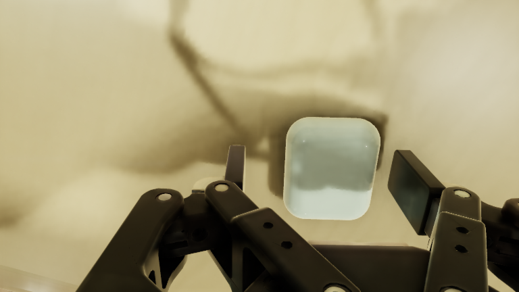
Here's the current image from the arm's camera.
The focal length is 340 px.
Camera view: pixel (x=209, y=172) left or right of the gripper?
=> left
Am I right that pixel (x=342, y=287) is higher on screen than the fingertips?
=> No
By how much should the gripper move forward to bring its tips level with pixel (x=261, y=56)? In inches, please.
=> 0.3
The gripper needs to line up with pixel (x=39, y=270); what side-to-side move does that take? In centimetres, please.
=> left 16.6
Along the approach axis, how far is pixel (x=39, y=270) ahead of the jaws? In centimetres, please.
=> 1.1
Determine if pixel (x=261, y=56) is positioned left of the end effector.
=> Yes
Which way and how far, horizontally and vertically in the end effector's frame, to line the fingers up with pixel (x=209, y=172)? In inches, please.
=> left 2.1, down 0.4
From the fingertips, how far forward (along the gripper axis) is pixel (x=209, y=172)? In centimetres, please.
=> 0.8
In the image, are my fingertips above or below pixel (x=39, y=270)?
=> Above
